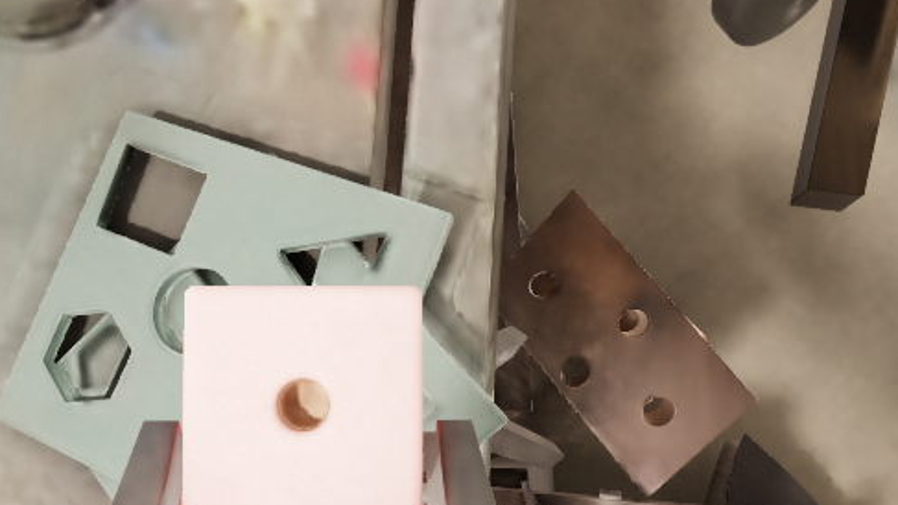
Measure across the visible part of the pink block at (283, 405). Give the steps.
True size ≈ 2.9 cm
Opposite edges: (182, 405), (421, 405)
Size in the image = 421 - 182 = 239 px
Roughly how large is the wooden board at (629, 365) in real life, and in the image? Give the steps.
True size ≈ 17.5 cm
Opposite edges: (523, 243), (702, 449)
Size in the image = sqrt((702 - 523)^2 + (449 - 243)^2) = 273 px
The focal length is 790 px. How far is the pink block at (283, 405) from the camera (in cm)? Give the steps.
Depth = focal length * true size / size in the image = 790 * 2.9 / 239 = 9.6 cm
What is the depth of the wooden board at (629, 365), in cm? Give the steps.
Depth = focal length * true size / size in the image = 790 * 17.5 / 273 = 50.6 cm
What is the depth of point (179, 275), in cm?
26.4
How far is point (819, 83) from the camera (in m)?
0.70
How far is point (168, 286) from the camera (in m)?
0.27
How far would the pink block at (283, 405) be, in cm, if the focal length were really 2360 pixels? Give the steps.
Depth = focal length * true size / size in the image = 2360 * 2.9 / 239 = 28.6 cm
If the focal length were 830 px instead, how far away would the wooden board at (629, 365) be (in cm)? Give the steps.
Depth = focal length * true size / size in the image = 830 * 17.5 / 273 = 53.2 cm
